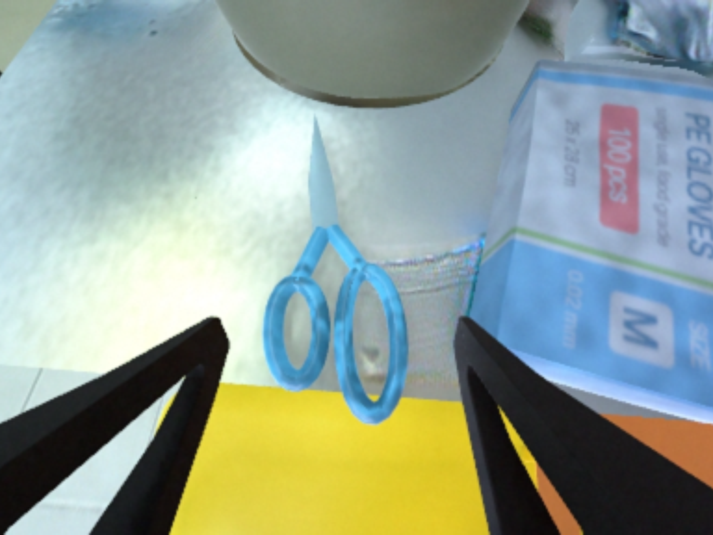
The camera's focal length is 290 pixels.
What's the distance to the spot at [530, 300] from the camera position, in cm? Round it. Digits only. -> 11
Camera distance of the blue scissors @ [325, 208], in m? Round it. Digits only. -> 0.16
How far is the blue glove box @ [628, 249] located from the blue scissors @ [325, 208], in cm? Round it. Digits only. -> 14
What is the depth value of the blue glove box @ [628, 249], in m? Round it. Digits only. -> 0.11
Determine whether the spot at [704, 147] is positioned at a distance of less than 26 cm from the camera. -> yes
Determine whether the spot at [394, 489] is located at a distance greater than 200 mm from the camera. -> yes
